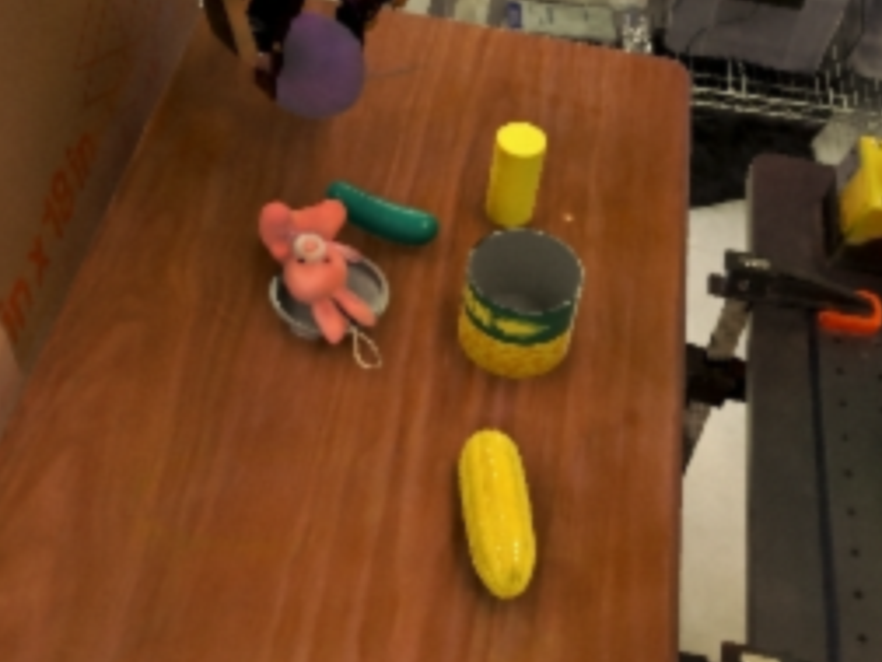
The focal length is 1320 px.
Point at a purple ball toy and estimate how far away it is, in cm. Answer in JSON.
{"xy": [313, 43], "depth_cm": 76.5}
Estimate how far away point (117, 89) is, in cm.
84.7
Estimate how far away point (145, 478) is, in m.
0.655
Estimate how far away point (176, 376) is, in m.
0.700
